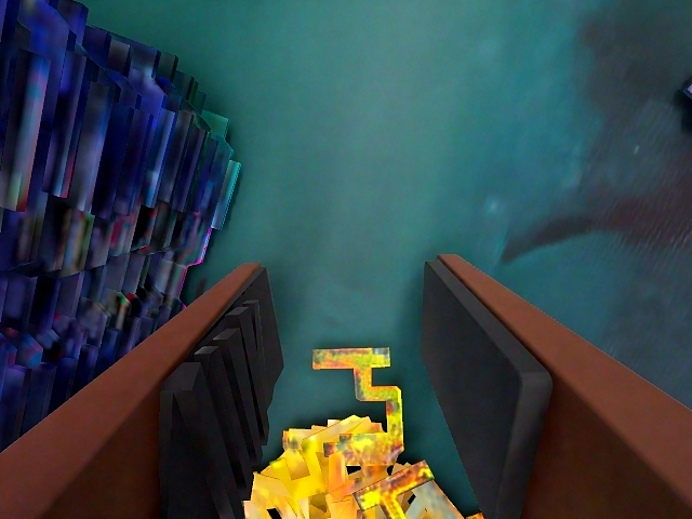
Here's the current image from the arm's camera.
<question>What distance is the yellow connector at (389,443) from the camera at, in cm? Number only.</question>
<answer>7.3</answer>
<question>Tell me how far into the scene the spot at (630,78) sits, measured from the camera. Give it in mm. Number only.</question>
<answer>67</answer>
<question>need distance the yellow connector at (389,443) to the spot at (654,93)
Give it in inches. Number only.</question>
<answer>4.4</answer>
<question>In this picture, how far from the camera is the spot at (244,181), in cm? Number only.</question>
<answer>7.1</answer>
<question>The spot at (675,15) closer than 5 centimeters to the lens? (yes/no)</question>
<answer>no</answer>
